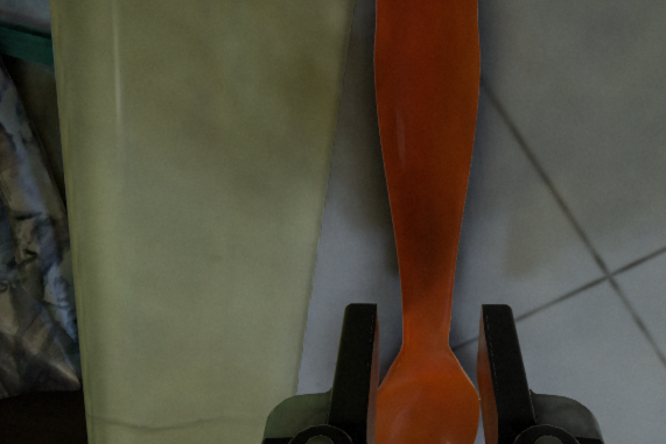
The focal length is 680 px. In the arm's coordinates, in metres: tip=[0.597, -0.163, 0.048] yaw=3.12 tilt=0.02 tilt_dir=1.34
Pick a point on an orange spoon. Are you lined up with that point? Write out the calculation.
Orange spoon: pixel (414, 75)
Spot straight below the gripper: (426, 301)
Gap right in the picture ≈ -0.003 m
Gap up in the picture ≈ 0.058 m
Picture right, in the arm's axes = (cos(yaw), sin(yaw)) = (cos(3.12), sin(3.12)) = (-1.000, 0.022)
Picture up, in the arm's axes = (-sin(yaw), cos(yaw)) = (-0.022, -1.000)
Move = gap right × picture right + gap up × picture up = -0.003 × (-1.000, 0.022) + 0.058 × (-0.022, -1.000) = (0.002, -0.058) m
New position = tip + move = (0.597, -0.163) + (0.002, -0.058) = (0.599, -0.221) m
Length of the move = √(0.002² + (-0.058)²) = 0.058 m
Lined up (within 0.02 m)? 0.058 ≥ 0.02, so no
